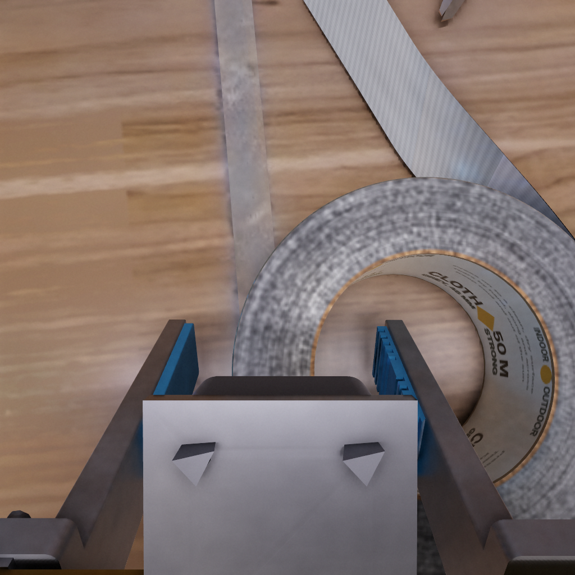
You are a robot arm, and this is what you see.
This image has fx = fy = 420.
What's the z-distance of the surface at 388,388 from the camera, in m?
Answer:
approx. 0.128 m
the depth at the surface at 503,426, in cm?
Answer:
approx. 15.4 cm
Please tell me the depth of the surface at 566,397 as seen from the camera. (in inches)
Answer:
approx. 5.3 in
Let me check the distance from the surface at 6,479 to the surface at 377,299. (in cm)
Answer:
approx. 17.6 cm
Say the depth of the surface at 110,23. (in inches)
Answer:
approx. 7.9 in
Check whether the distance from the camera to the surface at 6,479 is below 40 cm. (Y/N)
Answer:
Y
